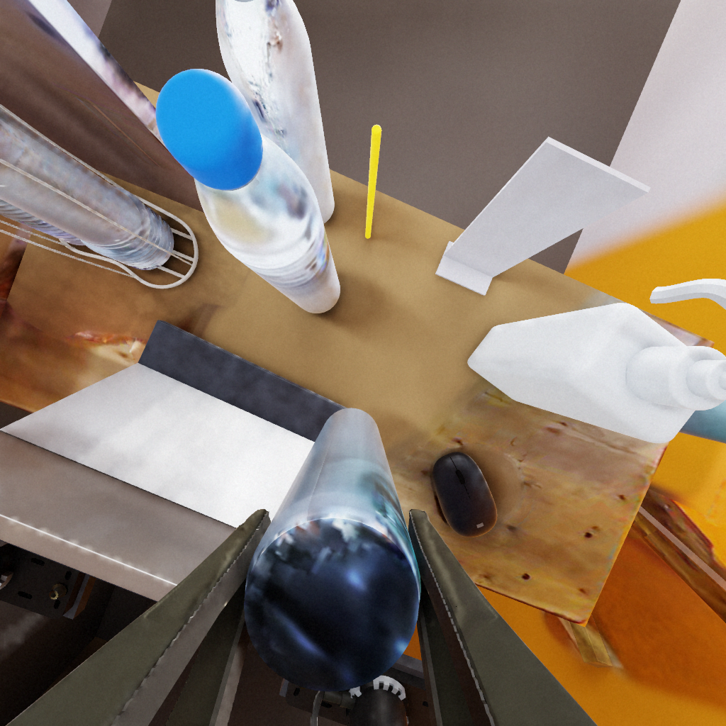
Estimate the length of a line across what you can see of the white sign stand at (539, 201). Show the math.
Physical size: about 16.0 cm
Edges: (438, 264), (601, 163)
Apparent size = sqrt((601 - 438)^2 + (264 - 163)^2) = 192 px
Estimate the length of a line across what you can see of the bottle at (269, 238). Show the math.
Physical size: about 4.8 cm
Edges: (239, 259), (318, 205)
Apparent size = sqrt((318 - 239)^2 + (259 - 205)^2) = 96 px
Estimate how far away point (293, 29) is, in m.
0.126
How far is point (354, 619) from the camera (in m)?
0.060
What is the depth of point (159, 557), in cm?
12.7
